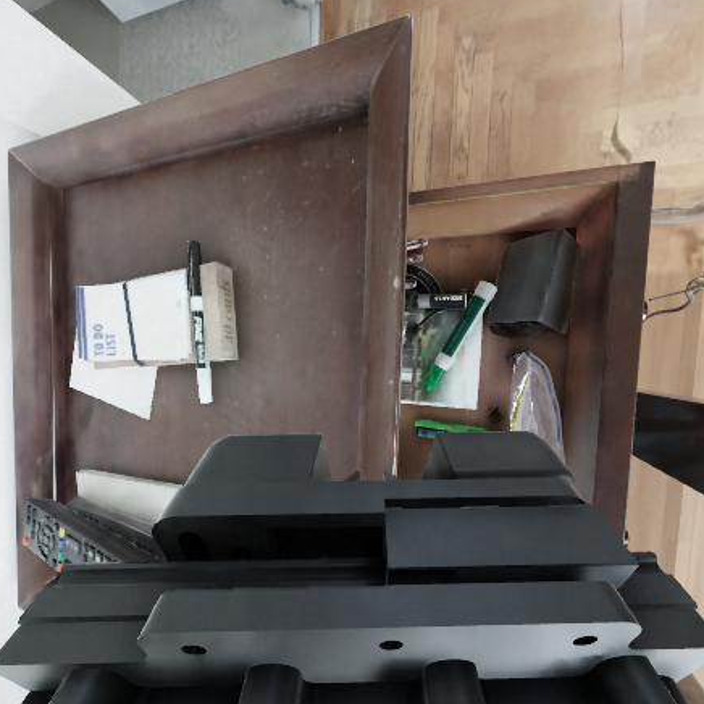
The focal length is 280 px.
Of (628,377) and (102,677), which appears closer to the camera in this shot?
(102,677)

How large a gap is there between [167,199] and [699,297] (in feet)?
3.396

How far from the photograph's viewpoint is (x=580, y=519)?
3.4cm

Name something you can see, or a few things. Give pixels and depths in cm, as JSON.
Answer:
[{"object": "cream booklet", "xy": [97, 488], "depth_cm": 31.3}, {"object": "notepad", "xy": [163, 335], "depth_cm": 26.0}, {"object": "dark case", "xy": [540, 264], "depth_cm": 23.5}, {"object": "green dry erase marker", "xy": [454, 341], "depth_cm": 27.6}]

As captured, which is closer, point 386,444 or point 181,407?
point 386,444

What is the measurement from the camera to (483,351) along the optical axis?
0.283 metres

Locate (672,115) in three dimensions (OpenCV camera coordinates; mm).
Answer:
(754, -542, 652)

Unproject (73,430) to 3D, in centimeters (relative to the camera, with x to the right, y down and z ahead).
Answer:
(-31.4, 9.5, 34.4)

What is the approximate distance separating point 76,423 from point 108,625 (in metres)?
0.421

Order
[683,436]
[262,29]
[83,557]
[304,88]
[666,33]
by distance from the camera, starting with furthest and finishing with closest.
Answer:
[262,29], [666,33], [683,436], [83,557], [304,88]

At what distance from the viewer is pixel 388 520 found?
35 millimetres

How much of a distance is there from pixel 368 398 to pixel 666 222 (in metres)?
0.927

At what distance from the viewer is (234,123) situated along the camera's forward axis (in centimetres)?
24.5

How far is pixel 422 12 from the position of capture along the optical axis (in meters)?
0.886

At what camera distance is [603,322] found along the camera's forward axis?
0.195 m

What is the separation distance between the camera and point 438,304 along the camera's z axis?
29.0cm

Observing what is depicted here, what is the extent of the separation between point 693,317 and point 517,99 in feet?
2.316

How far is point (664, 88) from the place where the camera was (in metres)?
0.661
